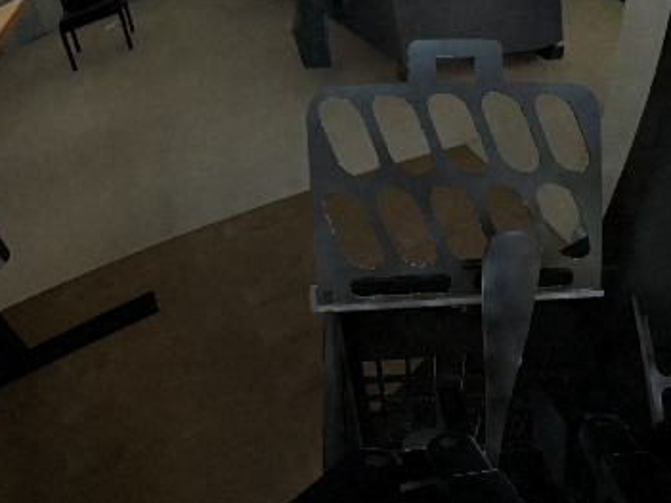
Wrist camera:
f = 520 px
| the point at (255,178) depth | 1.76 m |
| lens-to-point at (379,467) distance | 0.11 m |
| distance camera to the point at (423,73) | 0.14 m |
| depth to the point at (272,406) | 1.12 m |
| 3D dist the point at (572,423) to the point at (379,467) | 0.05 m |
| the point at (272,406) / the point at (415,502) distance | 1.06 m |
